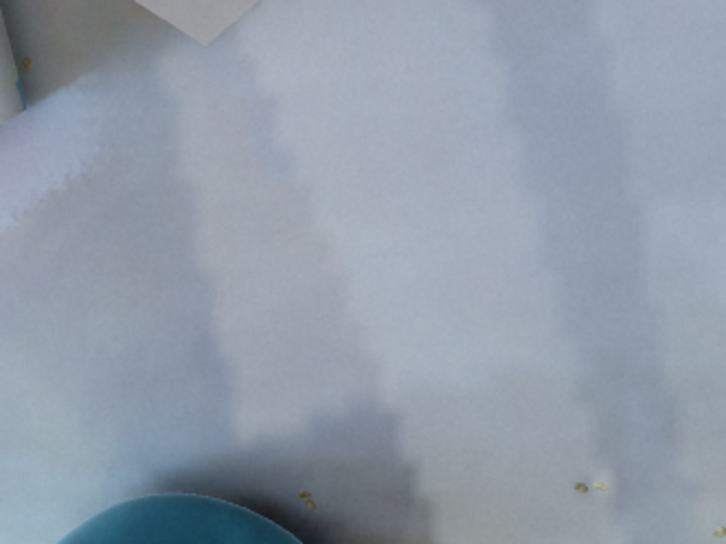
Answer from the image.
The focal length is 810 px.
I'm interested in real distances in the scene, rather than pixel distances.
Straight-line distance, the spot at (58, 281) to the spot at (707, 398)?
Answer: Somewhere around 17.7 centimeters.
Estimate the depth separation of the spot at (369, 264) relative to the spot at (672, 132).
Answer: Looks like 3.5 centimeters.
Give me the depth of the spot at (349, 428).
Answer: I'd say 23.6 centimeters.
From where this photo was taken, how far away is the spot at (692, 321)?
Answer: Somewhere near 19.2 centimeters.
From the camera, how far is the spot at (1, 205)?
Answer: It's 22.2 centimeters away.
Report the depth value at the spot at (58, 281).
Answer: The depth is 23.2 centimeters.
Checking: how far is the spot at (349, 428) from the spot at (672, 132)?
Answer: 12.2 centimeters or so.
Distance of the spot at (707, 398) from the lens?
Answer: 20.3 centimeters or so.
